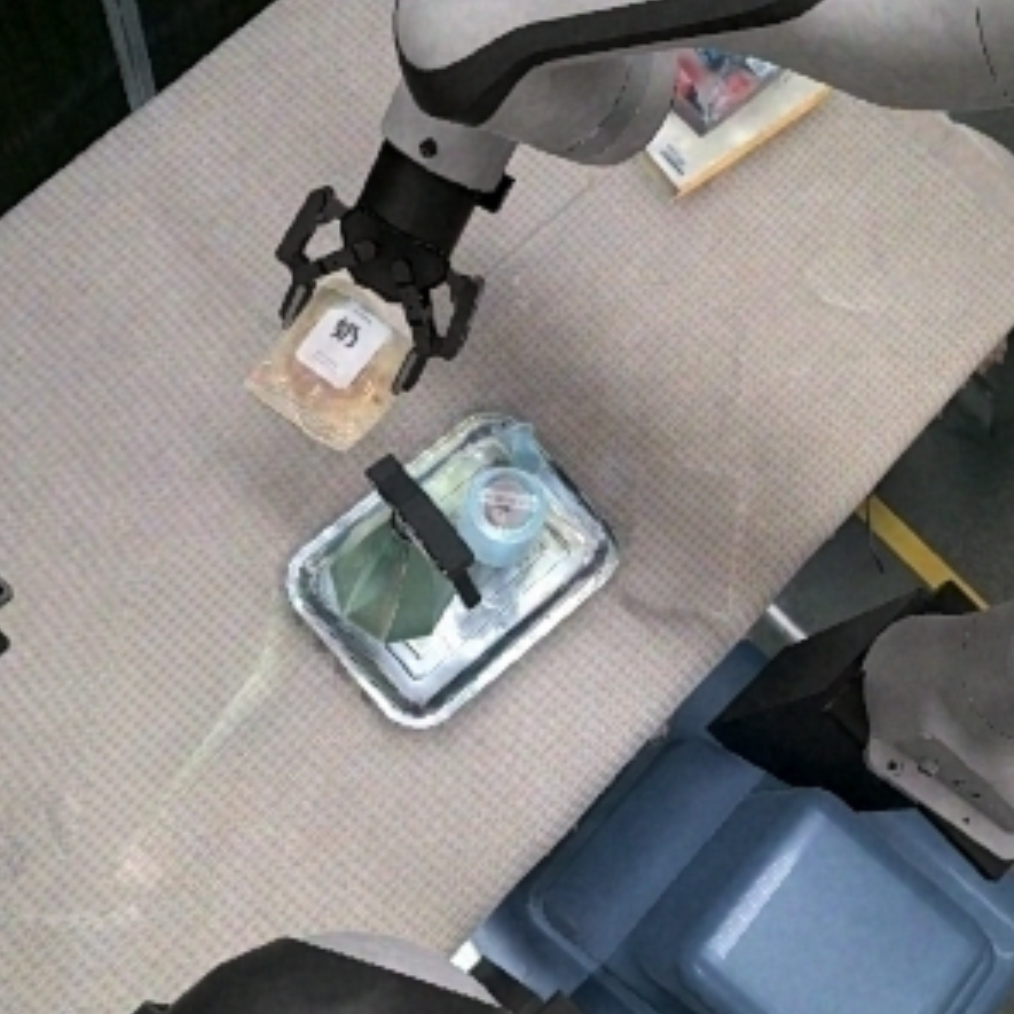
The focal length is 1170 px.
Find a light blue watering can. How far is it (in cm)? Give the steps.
Location: (503, 517)
Endpoints: (487, 563), (532, 426)
Size in the image = √((532 − 487)² + (563 − 426)²) = 144 px
Actual size ≈ 12.1 cm
Depth = focal length × actual size ÷ size in the image = 1170 × 12.1 ÷ 144 = 98.3 cm
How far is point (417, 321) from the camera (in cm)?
83.0
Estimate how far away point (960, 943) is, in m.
0.964
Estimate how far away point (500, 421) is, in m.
1.020
